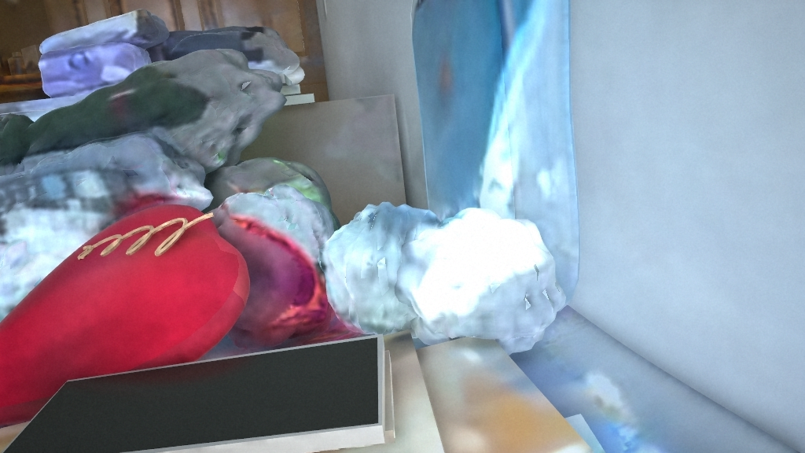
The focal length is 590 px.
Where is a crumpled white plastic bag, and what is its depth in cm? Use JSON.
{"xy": [370, 288], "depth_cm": 36.9}
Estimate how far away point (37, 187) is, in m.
0.396
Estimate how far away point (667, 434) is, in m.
0.263
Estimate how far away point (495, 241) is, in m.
0.341
